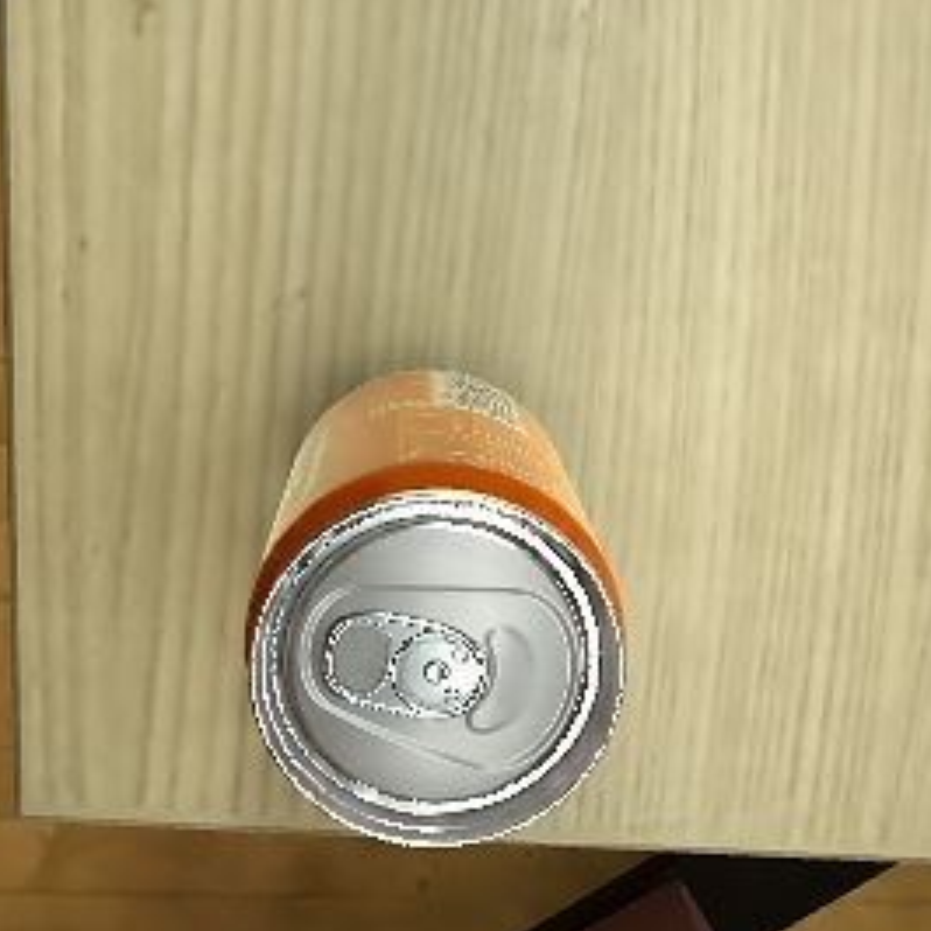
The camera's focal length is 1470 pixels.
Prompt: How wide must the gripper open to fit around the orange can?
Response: Approximately 0.053m

